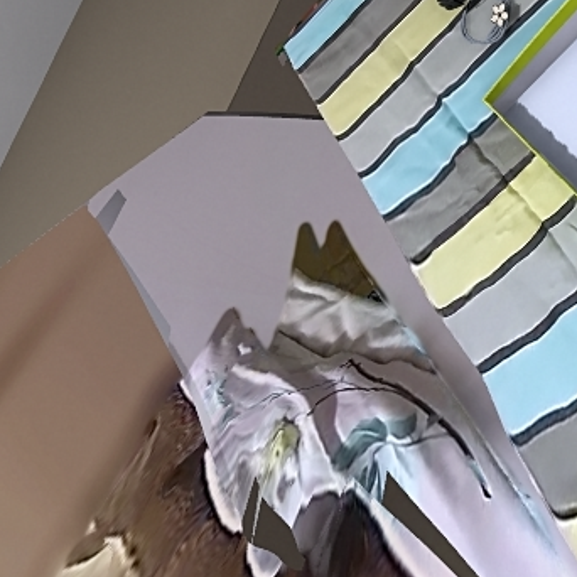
- Depth-wise, the spot at pixel (490, 479) or the spot at pixel (203, 522): which comes first?
1. the spot at pixel (490, 479) 2. the spot at pixel (203, 522)
- 1. the spot at pixel (490, 479)
- Need the closer of the spot at pixel (334, 177) and the spot at pixel (434, 405) to the camera.
1. the spot at pixel (434, 405) 2. the spot at pixel (334, 177)
- 1. the spot at pixel (434, 405)
- Of the spot at pixel (221, 483) and the spot at pixel (388, 436), which one is farther from the camera?
1. the spot at pixel (388, 436) 2. the spot at pixel (221, 483)
- 2. the spot at pixel (221, 483)
- How far is the spot at pixel (221, 483) located from the spot at pixel (388, 436)?
1. 270 millimetres 2. 179 millimetres
- 2. 179 millimetres
- What's the depth to the spot at pixel (275, 446)?
1. 131 millimetres 2. 222 millimetres 3. 376 millimetres 4. 635 millimetres
- 4. 635 millimetres
- Measure the straight-line distance from the spot at pixel (334, 177) to the spot at pixel (490, 479).
1. 209 millimetres 2. 435 millimetres
- 2. 435 millimetres
